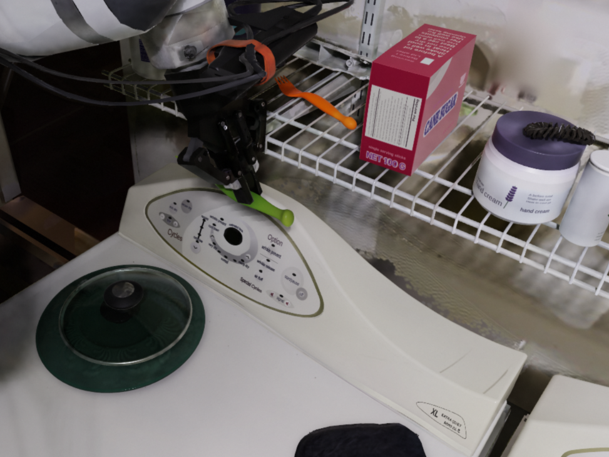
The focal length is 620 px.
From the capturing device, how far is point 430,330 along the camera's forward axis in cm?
85.0

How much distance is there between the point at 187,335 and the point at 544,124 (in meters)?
0.55

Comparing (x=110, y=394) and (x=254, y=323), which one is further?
(x=254, y=323)

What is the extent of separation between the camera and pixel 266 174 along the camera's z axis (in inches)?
49.86

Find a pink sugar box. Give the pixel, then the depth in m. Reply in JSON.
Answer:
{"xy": [404, 134], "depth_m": 0.683}

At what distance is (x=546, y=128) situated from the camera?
2.000 ft

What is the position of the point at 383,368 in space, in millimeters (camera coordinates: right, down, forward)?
(105, 187, 829)

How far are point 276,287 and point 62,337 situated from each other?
12.03 inches

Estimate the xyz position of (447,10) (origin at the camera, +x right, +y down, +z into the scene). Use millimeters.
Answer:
(206, -313, 890)

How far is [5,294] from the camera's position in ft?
6.84

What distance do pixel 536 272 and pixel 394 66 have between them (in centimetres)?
53.3

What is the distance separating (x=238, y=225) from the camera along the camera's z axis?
0.93 meters

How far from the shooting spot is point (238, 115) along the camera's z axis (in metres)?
0.65

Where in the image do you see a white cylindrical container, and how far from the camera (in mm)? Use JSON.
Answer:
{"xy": [599, 185], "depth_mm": 590}

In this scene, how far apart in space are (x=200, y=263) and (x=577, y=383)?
555 mm

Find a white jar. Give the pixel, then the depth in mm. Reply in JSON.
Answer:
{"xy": [537, 203], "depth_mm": 635}

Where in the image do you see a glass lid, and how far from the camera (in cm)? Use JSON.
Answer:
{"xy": [141, 318], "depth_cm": 85.8}

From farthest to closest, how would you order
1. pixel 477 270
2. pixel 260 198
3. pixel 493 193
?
1. pixel 477 270
2. pixel 260 198
3. pixel 493 193

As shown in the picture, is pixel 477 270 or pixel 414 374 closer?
pixel 414 374

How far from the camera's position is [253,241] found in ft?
3.01

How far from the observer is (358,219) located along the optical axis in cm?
118.7
